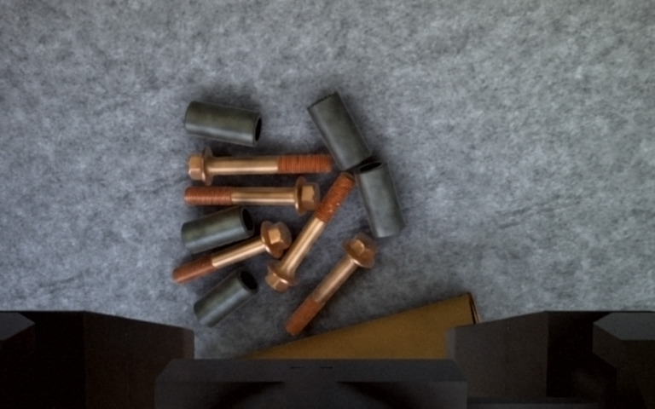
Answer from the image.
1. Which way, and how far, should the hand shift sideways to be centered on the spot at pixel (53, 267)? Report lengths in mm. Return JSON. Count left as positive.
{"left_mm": 163}
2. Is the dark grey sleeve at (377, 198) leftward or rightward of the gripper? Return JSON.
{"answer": "right"}
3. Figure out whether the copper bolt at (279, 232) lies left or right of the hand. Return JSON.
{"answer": "left"}
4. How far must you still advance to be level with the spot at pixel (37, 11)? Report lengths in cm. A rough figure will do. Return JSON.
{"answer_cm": 11}
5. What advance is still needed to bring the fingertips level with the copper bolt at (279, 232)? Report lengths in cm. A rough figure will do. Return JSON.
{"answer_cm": 10}
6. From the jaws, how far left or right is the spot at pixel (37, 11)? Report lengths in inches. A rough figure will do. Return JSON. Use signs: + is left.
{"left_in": 6}
